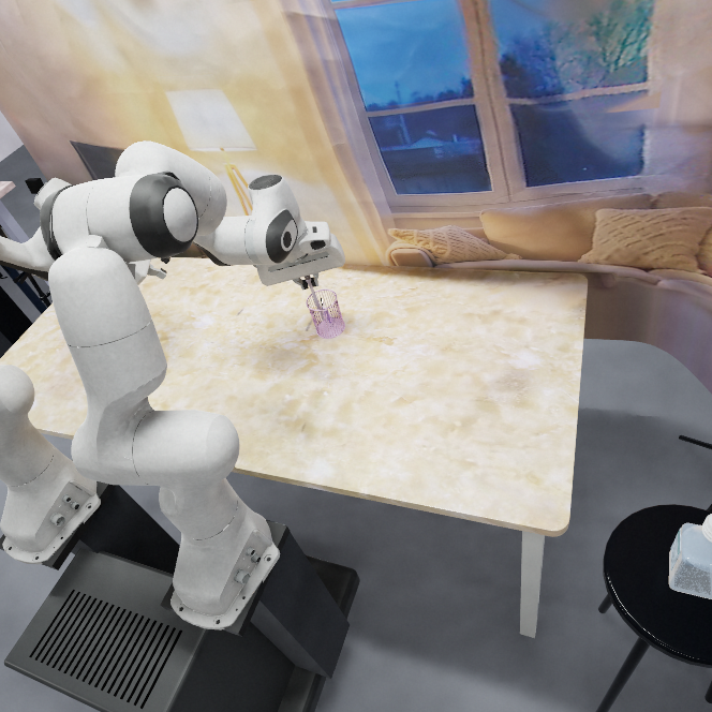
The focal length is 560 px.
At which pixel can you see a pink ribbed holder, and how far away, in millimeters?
[322, 331], 1412 millimeters

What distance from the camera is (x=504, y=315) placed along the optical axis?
1.349m

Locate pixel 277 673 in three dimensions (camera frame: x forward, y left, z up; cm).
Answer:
(136.3, 19.5, -79.0)

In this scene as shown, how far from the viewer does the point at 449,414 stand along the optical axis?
3.881 ft

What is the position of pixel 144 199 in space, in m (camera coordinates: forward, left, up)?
(0.683, 0.257, 0.190)

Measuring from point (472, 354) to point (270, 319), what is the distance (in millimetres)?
564

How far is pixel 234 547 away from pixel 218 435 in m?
0.285

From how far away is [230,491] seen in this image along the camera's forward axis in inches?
36.67

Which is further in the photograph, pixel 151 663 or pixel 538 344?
pixel 538 344

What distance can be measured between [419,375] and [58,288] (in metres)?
0.796

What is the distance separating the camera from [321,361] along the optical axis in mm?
1371

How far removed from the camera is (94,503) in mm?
1187

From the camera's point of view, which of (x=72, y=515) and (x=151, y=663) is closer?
(x=151, y=663)

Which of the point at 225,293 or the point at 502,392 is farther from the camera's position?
the point at 225,293

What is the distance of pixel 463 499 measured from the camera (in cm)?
104.3

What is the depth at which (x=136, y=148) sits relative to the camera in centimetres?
78.0

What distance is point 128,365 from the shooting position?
0.713m

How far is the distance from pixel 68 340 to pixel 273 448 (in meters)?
0.591
